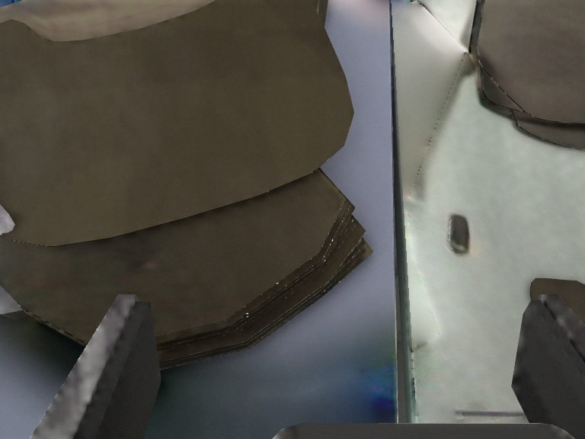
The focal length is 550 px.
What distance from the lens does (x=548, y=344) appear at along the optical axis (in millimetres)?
109

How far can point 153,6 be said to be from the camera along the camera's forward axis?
0.469 metres

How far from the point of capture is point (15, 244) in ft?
1.317

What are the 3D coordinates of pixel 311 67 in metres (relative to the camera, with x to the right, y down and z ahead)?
(0.015, -0.121, 0.442)

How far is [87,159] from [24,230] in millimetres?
69

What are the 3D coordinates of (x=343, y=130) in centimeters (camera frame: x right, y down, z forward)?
(3.9, -6.8, 42.2)

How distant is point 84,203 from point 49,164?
0.148 ft

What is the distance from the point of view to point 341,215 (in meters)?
0.403

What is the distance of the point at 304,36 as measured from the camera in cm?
45.2

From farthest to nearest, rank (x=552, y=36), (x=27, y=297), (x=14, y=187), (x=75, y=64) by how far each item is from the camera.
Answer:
(x=552, y=36) → (x=75, y=64) → (x=14, y=187) → (x=27, y=297)

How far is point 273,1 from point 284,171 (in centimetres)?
15.7

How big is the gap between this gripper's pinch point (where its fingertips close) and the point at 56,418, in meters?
0.059

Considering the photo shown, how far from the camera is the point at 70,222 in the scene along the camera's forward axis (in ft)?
1.324

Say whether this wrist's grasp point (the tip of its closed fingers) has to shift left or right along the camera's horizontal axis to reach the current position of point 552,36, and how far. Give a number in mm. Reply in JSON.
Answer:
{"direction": "right", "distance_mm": 224}

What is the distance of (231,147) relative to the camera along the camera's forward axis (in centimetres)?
41.9

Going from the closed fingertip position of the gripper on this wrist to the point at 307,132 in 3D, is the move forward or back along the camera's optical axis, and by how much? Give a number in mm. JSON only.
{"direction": "forward", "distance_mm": 298}

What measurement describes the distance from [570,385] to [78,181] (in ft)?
1.254

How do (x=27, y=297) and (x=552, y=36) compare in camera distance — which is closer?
(x=27, y=297)

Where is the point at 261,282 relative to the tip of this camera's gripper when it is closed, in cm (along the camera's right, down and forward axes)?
(-3.1, 1.7, 26.2)

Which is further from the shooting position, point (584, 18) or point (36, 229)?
point (584, 18)

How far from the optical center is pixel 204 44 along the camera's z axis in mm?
451

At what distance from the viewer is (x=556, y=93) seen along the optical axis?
0.479 metres

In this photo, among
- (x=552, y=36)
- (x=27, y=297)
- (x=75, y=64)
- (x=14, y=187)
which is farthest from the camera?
(x=552, y=36)

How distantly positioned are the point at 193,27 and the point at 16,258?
0.746ft

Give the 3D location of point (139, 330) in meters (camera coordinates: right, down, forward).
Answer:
(-0.030, 0.022, 0.110)

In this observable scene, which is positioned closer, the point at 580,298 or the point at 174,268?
the point at 174,268

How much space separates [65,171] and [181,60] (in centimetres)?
12.6
